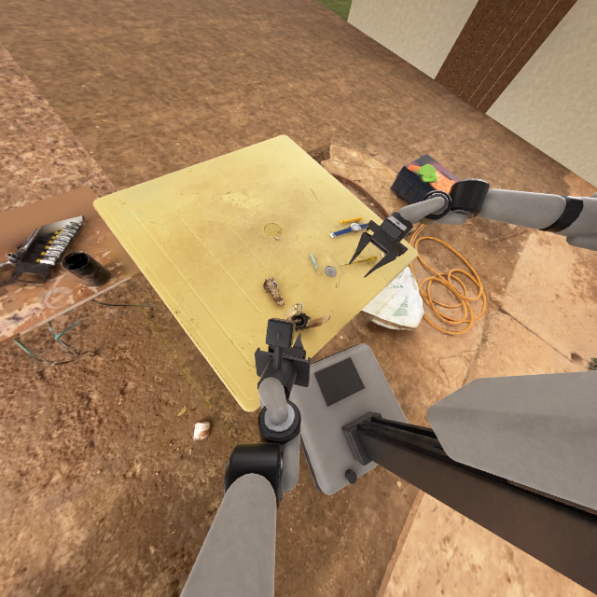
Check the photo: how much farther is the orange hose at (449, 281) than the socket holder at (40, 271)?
About 31.5 inches
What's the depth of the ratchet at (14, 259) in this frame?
About 27.9 inches
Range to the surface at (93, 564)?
About 29.5 inches
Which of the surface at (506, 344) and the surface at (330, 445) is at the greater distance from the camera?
The surface at (506, 344)
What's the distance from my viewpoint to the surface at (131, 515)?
About 32.1 inches
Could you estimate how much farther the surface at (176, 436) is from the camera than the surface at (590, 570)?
About 26.7 inches
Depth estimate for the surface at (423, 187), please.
About 65.6 inches
